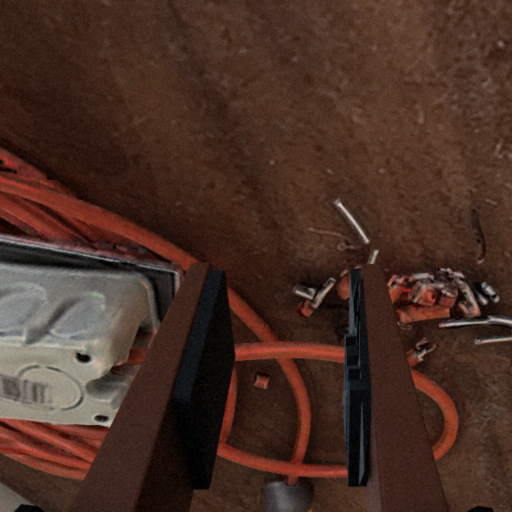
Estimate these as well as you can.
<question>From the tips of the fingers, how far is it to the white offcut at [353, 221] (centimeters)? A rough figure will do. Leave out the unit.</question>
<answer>13</answer>
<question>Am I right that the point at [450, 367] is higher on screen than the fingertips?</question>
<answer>no</answer>
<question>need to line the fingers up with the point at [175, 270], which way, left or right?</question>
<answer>left</answer>
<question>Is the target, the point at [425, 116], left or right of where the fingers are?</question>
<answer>right</answer>
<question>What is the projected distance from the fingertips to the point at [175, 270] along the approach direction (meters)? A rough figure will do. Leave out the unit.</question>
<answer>0.11</answer>
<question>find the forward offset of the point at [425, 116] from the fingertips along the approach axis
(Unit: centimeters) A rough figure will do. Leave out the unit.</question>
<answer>11</answer>
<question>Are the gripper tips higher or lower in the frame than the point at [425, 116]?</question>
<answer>lower</answer>
